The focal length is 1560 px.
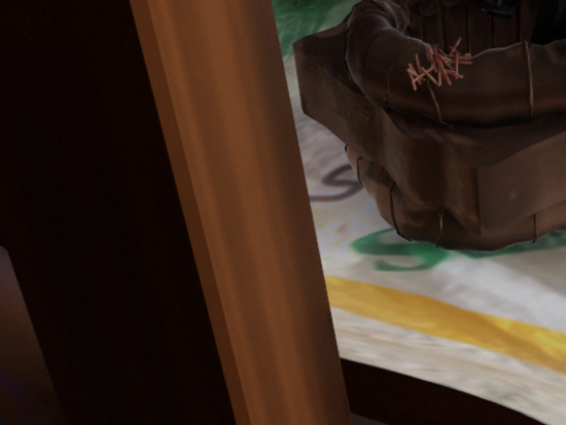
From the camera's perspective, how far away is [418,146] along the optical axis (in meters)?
0.495

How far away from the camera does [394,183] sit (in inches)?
20.62

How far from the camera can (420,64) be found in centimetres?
49.0

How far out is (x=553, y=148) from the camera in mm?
487

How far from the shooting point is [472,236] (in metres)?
0.511

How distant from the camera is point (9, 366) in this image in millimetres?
374

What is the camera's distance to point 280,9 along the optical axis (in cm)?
69.0

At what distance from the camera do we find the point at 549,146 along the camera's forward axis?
1.593 ft

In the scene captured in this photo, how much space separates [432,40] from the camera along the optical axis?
1.844 ft
